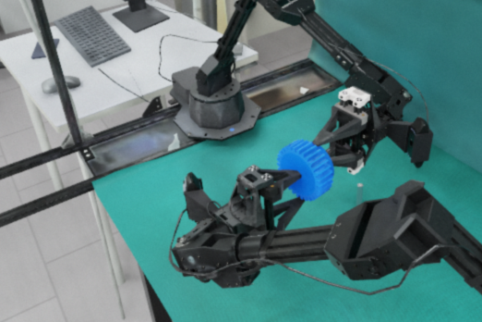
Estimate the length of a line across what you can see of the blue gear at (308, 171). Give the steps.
Physical size ≈ 9.4 cm
Edge pixels: (291, 143), (322, 194)
Size in the image = √((322 − 291)² + (194 − 143)²) = 60 px
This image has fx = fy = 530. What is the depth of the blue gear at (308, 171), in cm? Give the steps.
Distance from the camera = focal length × physical size / size in the image = 530 × 9.4 / 60 = 83.0 cm
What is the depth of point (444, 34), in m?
1.134
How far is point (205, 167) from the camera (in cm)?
121.9
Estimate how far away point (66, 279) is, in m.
1.913
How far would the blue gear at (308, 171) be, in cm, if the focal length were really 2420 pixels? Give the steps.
Distance from the camera = focal length × physical size / size in the image = 2420 × 9.4 / 60 = 379.1 cm
